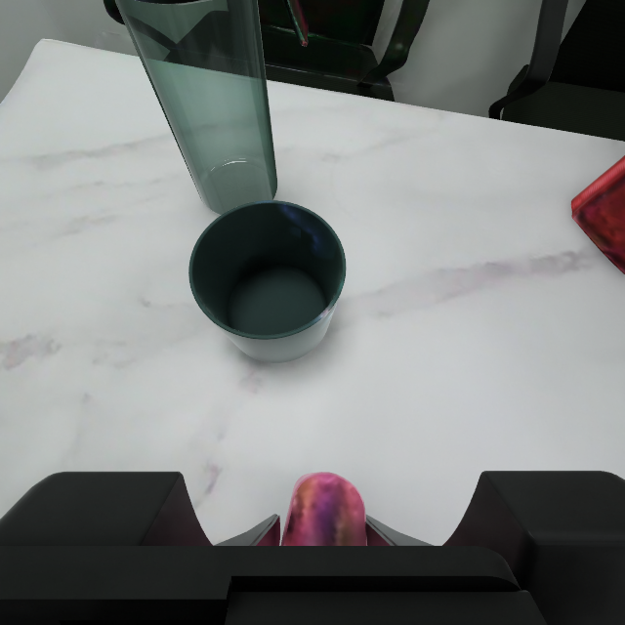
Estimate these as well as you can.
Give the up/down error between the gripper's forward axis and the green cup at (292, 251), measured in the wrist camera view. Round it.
9 centimeters up.
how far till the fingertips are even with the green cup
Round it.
16 centimeters.
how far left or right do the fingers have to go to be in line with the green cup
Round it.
2 centimeters to the left.
